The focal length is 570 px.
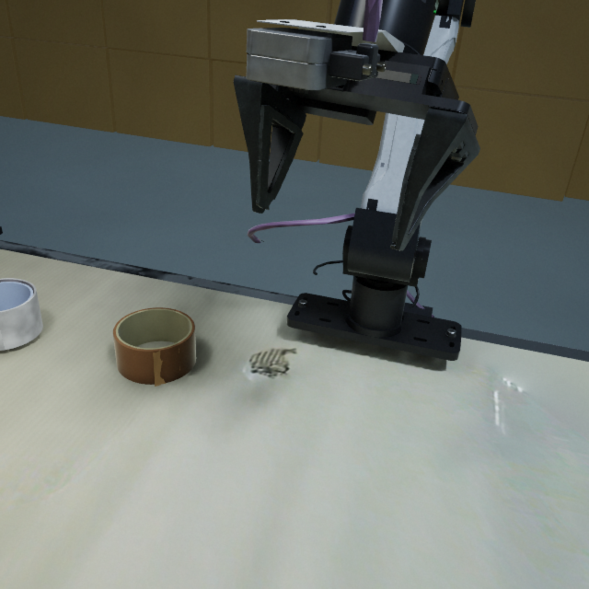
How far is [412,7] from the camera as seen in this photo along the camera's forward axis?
12.62 inches

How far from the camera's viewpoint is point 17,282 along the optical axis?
0.676 meters

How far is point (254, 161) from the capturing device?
358 mm

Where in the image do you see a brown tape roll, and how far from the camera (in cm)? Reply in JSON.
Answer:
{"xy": [143, 322], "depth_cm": 65.6}

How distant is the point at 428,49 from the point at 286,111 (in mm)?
258

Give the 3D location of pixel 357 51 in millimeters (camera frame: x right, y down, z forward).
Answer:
(29, -113, 267)

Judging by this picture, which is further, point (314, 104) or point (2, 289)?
point (2, 289)

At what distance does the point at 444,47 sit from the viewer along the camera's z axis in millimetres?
558

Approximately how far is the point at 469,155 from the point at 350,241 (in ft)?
0.821

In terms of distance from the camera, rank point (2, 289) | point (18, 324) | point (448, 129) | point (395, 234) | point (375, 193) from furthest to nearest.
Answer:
point (2, 289) → point (18, 324) → point (375, 193) → point (395, 234) → point (448, 129)

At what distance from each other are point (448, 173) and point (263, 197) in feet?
0.380

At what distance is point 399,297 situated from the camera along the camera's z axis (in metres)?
0.634

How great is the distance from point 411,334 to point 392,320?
31mm

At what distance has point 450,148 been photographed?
30.5cm

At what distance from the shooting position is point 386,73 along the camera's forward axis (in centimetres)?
30.9

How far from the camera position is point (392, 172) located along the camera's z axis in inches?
22.64

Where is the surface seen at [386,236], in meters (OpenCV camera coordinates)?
(0.092, -0.058, 0.578)

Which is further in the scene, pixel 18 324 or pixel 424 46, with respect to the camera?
pixel 18 324
